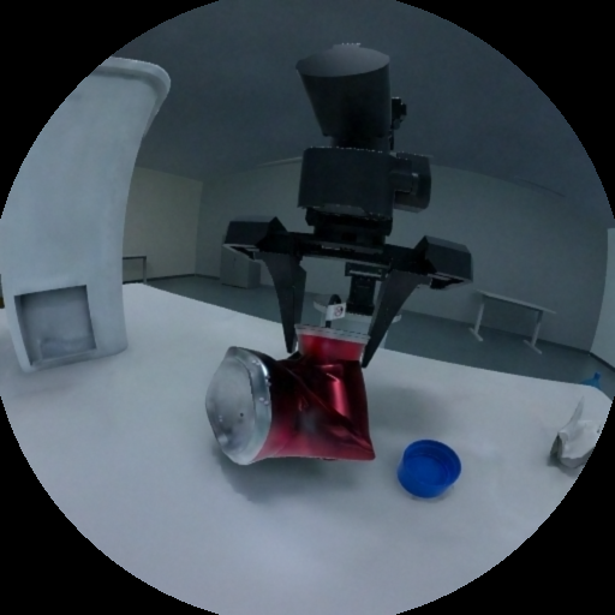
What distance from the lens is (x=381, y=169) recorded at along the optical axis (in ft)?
0.267

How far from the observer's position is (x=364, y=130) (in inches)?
4.29

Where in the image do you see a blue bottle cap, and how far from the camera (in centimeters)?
(421, 471), 9.6 centimeters

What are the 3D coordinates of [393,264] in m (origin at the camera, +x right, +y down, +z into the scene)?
(0.062, -0.031, 0.148)

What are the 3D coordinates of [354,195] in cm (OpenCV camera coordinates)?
(2.1, -5.0, 8.8)

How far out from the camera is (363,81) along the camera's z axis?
69 millimetres

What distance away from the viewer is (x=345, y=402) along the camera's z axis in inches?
4.26

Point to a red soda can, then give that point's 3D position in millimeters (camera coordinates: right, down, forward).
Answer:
(326, 370), at (11, 38, 127)

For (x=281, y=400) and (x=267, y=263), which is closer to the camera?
(x=281, y=400)

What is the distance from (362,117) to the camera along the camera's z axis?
97mm

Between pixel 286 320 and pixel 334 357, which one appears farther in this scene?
pixel 286 320

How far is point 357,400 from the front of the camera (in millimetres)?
111

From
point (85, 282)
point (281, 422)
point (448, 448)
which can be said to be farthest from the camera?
point (85, 282)

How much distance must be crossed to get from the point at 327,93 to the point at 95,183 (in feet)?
0.712

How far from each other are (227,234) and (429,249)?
0.142 m

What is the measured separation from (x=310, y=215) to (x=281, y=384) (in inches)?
4.23

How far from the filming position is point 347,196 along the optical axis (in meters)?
0.089

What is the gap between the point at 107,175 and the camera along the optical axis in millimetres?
123

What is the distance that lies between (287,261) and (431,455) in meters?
0.164
